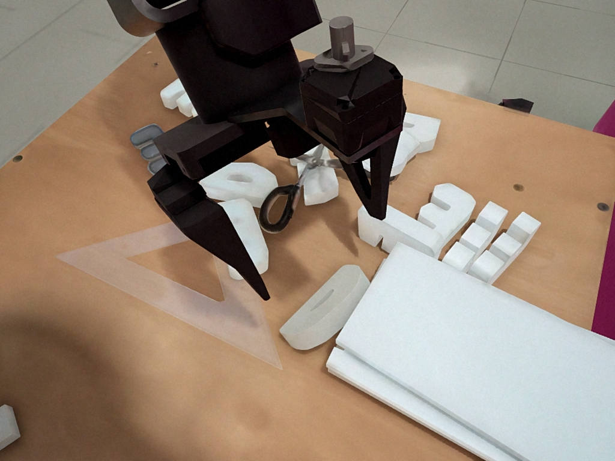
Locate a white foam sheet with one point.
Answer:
(405,328)

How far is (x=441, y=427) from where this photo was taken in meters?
0.261

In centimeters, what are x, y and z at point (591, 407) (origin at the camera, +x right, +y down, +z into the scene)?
(15.8, 9.9, 25.1)

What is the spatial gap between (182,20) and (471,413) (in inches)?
9.72

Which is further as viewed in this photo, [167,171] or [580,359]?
[580,359]

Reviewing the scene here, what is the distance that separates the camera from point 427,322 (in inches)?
11.13

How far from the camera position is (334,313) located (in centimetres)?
29.3

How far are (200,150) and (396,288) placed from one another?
165 millimetres

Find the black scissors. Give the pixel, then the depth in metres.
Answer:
[265, 223], 0.363 metres

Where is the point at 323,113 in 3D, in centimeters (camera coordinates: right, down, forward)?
(0.5, -3.8, 14.5)

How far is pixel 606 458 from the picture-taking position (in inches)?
9.32

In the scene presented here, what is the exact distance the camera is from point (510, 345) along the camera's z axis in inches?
10.72

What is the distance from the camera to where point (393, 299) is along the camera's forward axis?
0.292m

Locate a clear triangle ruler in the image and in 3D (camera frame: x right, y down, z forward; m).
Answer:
(216, 317), at (-0.067, 0.064, 0.331)

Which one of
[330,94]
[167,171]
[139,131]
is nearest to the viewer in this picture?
[330,94]

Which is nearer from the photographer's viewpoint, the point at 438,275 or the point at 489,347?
the point at 489,347

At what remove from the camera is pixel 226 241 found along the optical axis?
21.1cm

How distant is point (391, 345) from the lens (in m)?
0.275

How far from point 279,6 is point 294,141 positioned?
0.057m

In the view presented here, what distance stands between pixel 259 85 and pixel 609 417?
0.840 feet
